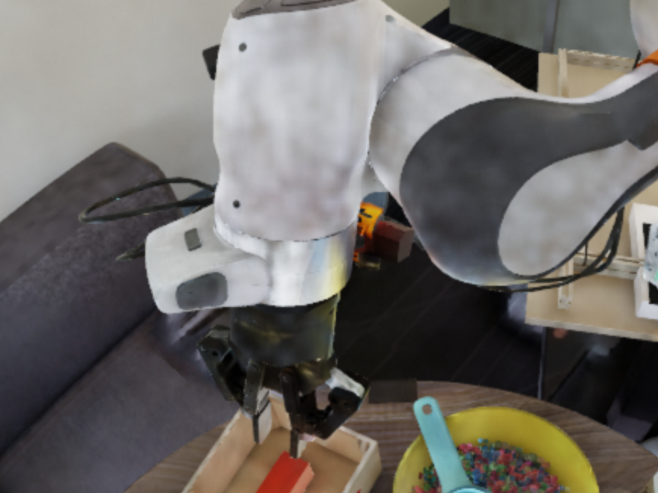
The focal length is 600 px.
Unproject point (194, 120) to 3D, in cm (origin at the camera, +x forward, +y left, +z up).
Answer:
(181.0, 41.6, 39.6)

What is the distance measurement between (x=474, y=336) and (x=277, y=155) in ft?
5.444

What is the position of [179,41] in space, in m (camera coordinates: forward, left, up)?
(1.636, 0.432, 0.595)

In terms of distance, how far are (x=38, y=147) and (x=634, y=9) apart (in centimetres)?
143.9

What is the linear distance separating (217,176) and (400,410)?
1526 mm

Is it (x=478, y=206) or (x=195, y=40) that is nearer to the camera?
(x=478, y=206)

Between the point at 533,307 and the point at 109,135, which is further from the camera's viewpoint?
the point at 109,135

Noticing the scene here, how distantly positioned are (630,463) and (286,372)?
0.356 m

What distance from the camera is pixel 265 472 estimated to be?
0.552 m

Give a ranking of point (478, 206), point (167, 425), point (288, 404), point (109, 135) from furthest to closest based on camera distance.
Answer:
point (109, 135)
point (167, 425)
point (288, 404)
point (478, 206)

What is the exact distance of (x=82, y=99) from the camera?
1481mm

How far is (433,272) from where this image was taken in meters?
2.060

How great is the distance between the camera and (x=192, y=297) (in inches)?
13.31

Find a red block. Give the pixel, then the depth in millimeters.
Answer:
(280, 489), 508 millimeters

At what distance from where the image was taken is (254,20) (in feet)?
0.908

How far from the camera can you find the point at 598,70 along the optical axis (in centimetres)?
155.7

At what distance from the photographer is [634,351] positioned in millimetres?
1509

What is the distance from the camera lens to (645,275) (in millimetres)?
961
